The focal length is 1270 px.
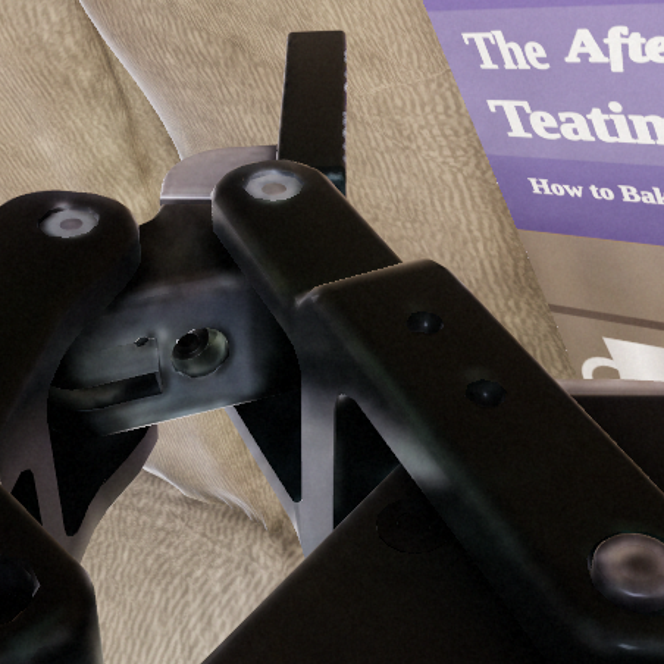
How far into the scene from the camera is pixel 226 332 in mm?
121

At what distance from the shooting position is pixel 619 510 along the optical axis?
8.0 cm

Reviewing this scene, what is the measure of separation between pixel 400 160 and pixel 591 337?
71 millimetres

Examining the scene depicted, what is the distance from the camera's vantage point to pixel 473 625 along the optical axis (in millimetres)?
81

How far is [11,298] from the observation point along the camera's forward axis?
0.345 ft

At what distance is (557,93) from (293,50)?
0.464 ft

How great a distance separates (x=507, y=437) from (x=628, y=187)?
21.3 cm

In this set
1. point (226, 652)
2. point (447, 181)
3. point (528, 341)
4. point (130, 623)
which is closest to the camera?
point (226, 652)

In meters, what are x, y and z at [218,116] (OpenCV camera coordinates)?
(-0.037, -0.070, 0.412)

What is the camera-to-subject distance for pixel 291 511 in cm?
12.0

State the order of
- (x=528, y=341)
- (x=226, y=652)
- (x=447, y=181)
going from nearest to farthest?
(x=226, y=652), (x=447, y=181), (x=528, y=341)

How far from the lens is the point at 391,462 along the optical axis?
0.11m

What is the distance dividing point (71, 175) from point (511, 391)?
0.42 meters

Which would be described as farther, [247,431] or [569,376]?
[569,376]

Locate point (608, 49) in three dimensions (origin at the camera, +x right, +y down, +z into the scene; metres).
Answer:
(0.058, -0.059, 0.262)

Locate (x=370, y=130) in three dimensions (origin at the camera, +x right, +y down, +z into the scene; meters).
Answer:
(0.011, -0.056, 0.352)

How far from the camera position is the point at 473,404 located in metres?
0.09

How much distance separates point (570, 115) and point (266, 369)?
0.18 m

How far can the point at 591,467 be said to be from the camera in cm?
8.3

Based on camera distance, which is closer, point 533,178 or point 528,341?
point 533,178

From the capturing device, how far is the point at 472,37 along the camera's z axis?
11.18 inches

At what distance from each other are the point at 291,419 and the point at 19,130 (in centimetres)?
39.1
